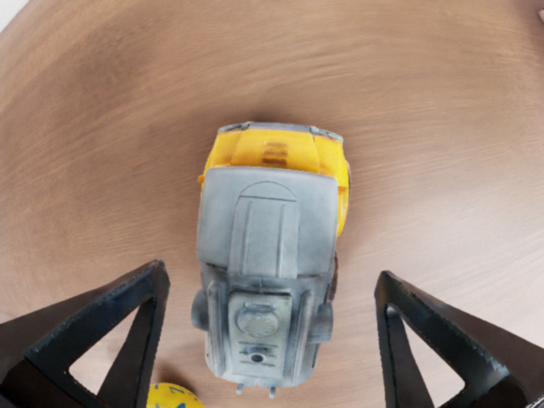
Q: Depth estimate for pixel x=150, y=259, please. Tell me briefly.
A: Estimated at 144 millimetres.
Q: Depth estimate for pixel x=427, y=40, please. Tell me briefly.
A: Estimated at 113 millimetres.
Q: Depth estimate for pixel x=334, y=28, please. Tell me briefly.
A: Estimated at 117 millimetres.
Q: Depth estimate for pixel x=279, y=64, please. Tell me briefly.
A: Estimated at 123 millimetres.
